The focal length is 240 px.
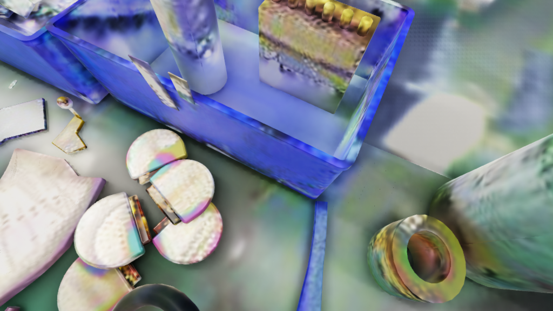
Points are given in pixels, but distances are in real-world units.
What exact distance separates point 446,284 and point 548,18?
274 millimetres

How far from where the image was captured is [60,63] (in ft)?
0.396

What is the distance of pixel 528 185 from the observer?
0.081m

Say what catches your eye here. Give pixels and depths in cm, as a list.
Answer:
- white rounded disc (120, 223): 11.5 cm

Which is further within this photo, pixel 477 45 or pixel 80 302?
pixel 477 45

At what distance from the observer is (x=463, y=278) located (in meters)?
0.095

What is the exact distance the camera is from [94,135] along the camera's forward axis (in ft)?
0.466

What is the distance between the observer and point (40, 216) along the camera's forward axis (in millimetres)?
118

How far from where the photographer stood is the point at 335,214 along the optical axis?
131 millimetres

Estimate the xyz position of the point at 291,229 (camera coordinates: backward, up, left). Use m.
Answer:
(-0.126, -0.039, -0.008)

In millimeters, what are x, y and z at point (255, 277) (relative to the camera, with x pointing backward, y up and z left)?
(-116, -59, 10)

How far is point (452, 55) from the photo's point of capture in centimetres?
18.7

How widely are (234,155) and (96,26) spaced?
0.095 metres

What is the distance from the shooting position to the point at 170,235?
11.6cm

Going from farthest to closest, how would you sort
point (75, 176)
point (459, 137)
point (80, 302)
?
point (459, 137) → point (75, 176) → point (80, 302)

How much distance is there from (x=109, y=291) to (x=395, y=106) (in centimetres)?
18.9

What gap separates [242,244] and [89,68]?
4.70 inches
